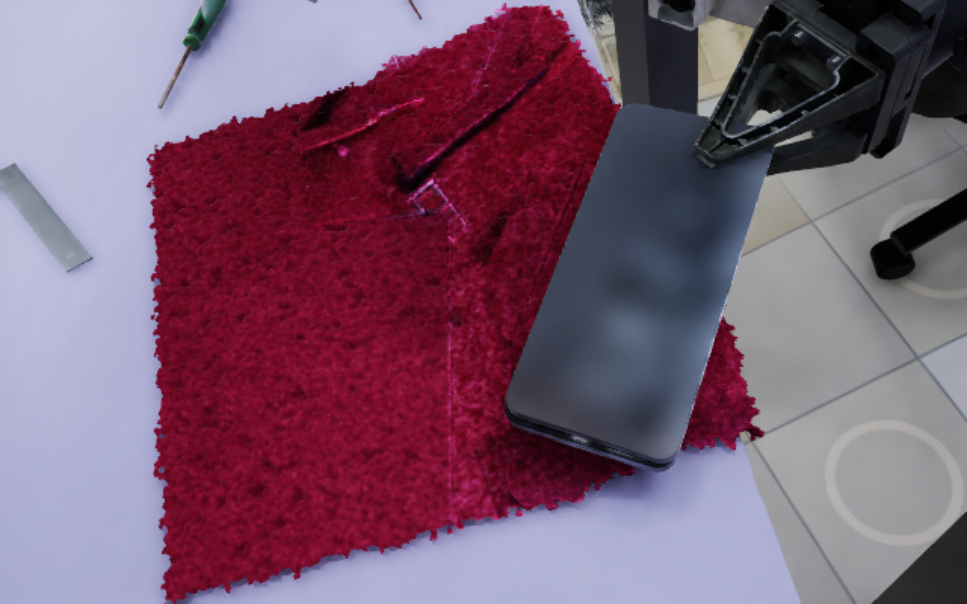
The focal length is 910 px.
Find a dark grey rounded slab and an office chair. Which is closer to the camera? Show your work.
Dark grey rounded slab: pixel (674, 257), depth ≈ 38.3 cm
Office chair: pixel (889, 268), depth ≈ 129.0 cm
Comparison: 38.3 < 129.0
Closer to the camera: dark grey rounded slab
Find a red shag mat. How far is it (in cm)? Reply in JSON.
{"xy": [330, 332], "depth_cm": 44.2}
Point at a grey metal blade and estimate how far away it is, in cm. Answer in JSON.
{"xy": [71, 255], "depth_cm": 50.1}
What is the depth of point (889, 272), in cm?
130.2
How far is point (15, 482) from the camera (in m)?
0.44
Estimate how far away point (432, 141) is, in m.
0.49
